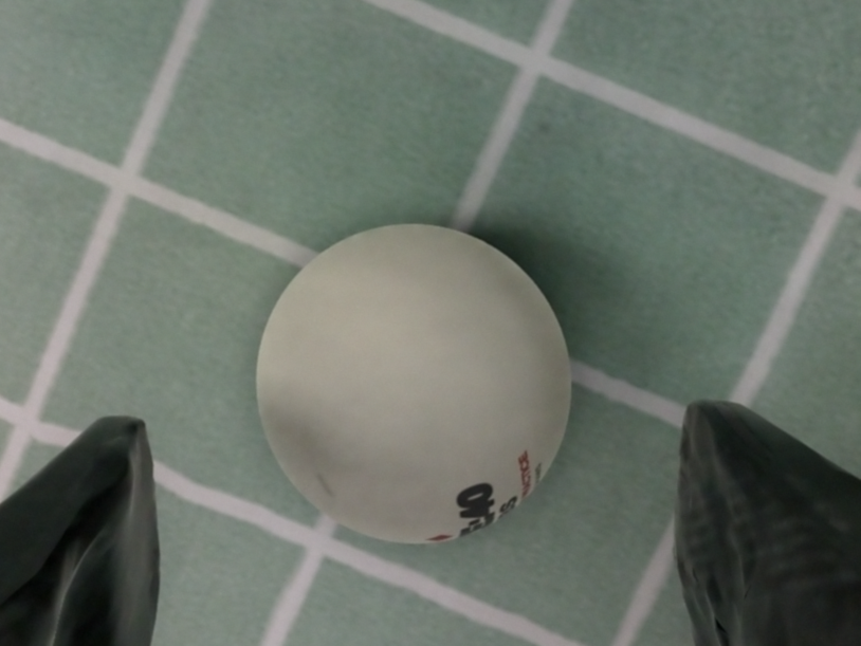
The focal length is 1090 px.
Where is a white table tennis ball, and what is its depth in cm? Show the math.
Pixel: (400, 418)
Edge pixels: (413, 224), (413, 543)
Size in the image = 543 − 224 = 319 px
Real size ≈ 3.8 cm
Depth = focal length × real size / size in the image = 1090 × 3.8 / 319 = 13.0 cm
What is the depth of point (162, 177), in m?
0.16
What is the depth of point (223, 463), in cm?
16.5
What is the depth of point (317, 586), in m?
0.17
